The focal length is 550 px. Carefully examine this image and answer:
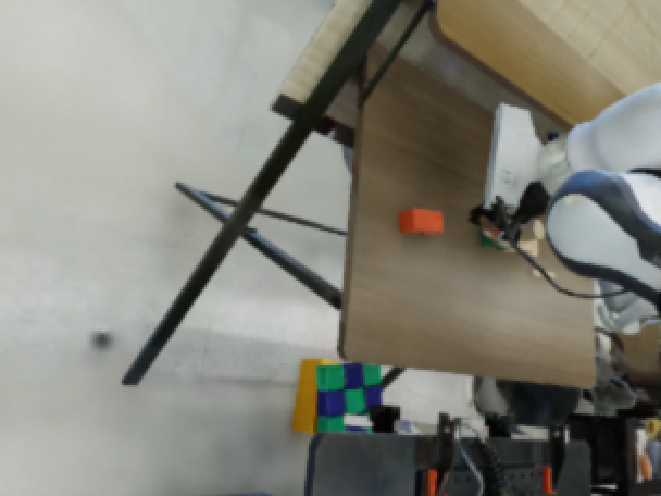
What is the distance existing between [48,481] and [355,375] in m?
0.676

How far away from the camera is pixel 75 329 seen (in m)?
1.147

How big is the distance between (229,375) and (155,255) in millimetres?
329

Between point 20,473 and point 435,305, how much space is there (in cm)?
83.4

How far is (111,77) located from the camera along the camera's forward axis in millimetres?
1270

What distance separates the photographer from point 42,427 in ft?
3.569

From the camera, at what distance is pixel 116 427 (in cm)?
116.5

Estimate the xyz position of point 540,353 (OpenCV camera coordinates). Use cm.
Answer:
(36.6, 18.3, 92.6)

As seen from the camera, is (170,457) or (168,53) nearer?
(170,457)

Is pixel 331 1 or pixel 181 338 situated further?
pixel 331 1

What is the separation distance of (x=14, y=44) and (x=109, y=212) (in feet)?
1.217

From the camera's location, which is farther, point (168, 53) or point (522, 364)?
point (168, 53)

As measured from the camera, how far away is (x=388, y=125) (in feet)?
2.545

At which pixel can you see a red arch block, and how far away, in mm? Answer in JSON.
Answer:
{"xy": [425, 220], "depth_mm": 750}

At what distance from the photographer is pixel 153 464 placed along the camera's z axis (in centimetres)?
119.7

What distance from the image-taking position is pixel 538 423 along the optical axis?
72.45 inches

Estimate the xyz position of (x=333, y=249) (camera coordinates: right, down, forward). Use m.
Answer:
(0.014, 0.003, 1.582)

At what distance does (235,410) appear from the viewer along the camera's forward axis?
1.328 metres
